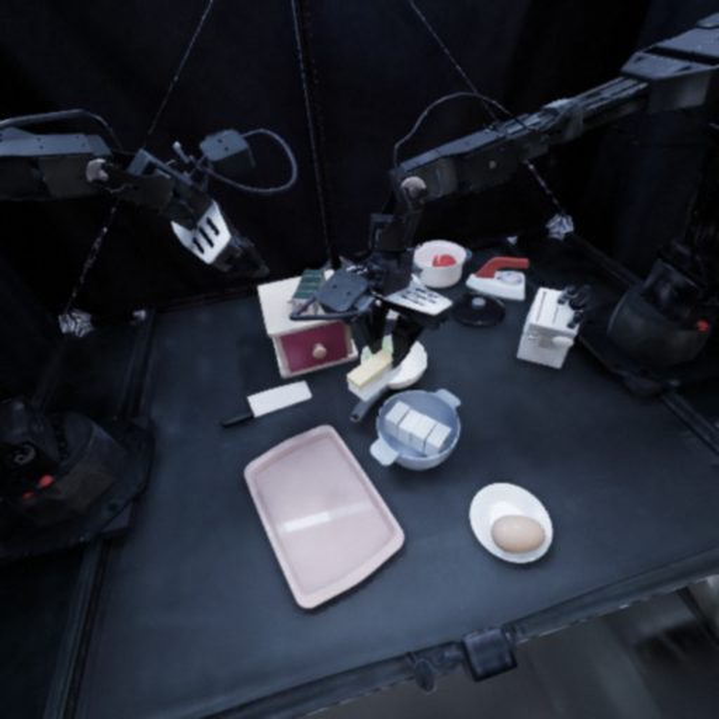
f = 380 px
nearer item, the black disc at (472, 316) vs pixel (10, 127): Pixel (10, 127)
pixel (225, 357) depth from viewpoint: 29.6 inches
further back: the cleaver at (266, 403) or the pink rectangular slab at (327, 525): The cleaver
